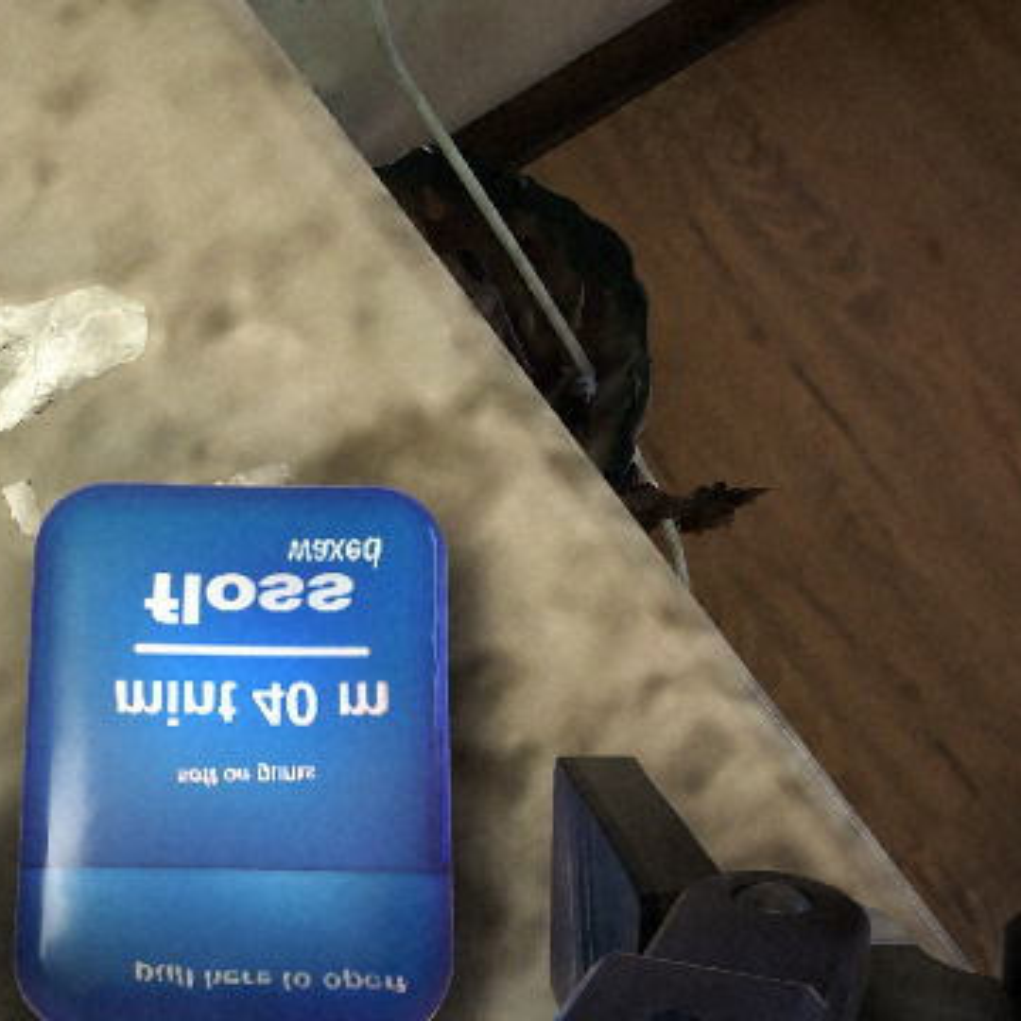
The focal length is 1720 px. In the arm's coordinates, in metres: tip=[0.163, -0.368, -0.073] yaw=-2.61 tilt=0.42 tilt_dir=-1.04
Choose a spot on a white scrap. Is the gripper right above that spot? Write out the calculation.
White scrap: at (72, 355)
Where the gripper would land: (229, 861)
Gap right in the picture ≈ -0.017 m
Gap up in the picture ≈ 0.053 m
Picture right, in the arm's axes = (cos(yaw), sin(yaw)) = (cos(-2.61), sin(-2.61)) = (-0.862, -0.507)
Picture up, in the arm's axes = (-sin(yaw), cos(yaw)) = (0.507, -0.862)
Move = gap right × picture right + gap up × picture up = -0.017 × (-0.862, -0.507) + 0.053 × (0.507, -0.862) = (0.042, -0.037) m
Target = tip + move = (0.163, -0.368) + (0.042, -0.037) = (0.205, -0.405) m
Distance to move = √(0.042² + (-0.037)²) = 0.056 m
Lined up (within 0.02 m)? 0.056 ≥ 0.02, so no
